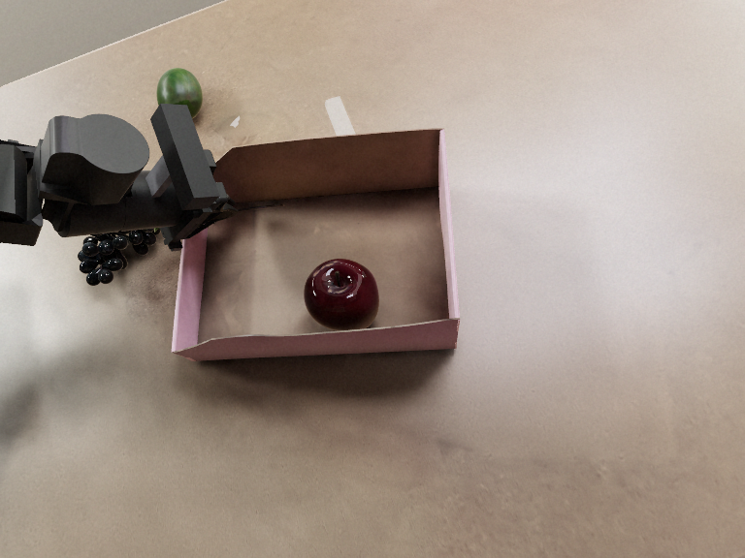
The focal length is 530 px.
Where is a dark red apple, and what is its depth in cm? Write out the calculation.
Pixel: (354, 303)
Endpoints: (303, 294), (379, 294)
Span in pixels = 379 - 303 = 76 px
True span ≈ 7.9 cm
Depth = focal length × true span / span in pixels = 530 × 7.9 / 76 = 55.1 cm
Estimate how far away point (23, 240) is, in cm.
44.4
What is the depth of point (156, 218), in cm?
50.9
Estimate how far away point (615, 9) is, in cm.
71.6
